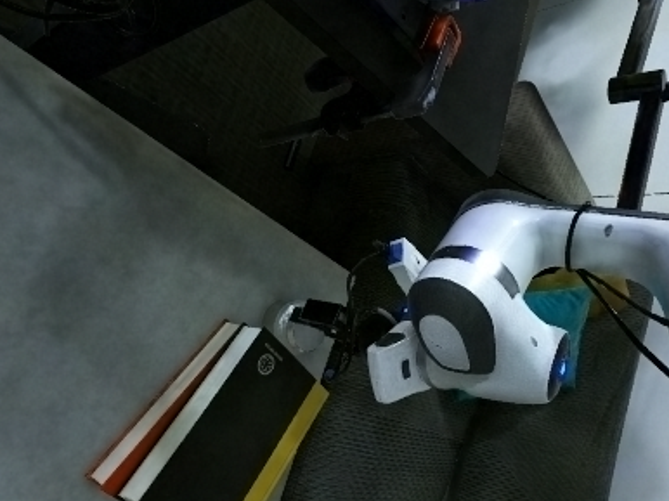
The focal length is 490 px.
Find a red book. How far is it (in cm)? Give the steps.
Pixel: (146, 425)
Endpoints: (99, 488), (220, 322)
Apparent size = sqrt((220 - 99)^2 + (488 - 322)^2) = 205 px
True size ≈ 23.3 cm
Depth = focal length * true size / apparent size = 490 * 23.3 / 205 = 55.7 cm
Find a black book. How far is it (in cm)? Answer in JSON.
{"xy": [257, 404], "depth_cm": 60.4}
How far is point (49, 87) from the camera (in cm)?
47.8
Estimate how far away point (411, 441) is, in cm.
108.2
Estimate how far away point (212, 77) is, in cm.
107.2
